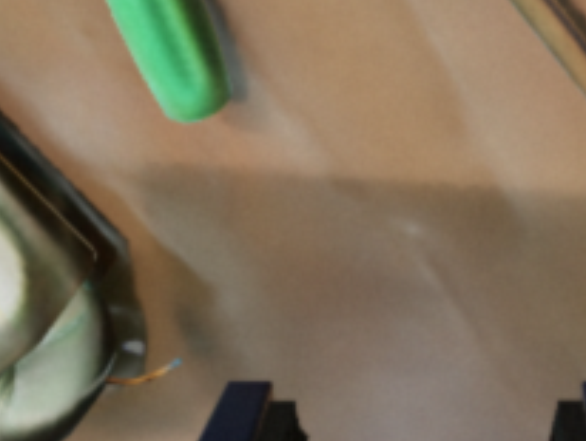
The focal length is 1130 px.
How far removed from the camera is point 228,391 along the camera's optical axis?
0.303 feet

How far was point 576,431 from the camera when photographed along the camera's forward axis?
0.277ft

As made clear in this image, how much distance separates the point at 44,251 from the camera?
0.154 m

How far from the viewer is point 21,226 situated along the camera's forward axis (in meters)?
0.153

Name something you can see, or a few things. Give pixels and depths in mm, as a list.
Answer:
- small green screwdriver (166, 58): 129 mm

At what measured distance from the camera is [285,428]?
88 mm

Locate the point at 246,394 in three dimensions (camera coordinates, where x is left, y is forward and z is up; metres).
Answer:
(0.003, 0.092, -0.013)

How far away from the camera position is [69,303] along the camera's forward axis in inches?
6.19

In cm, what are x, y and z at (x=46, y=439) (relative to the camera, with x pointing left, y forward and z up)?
(3.4, 17.0, -3.0)

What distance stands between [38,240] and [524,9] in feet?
0.245

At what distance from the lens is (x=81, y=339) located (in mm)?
163

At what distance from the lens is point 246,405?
0.295 feet
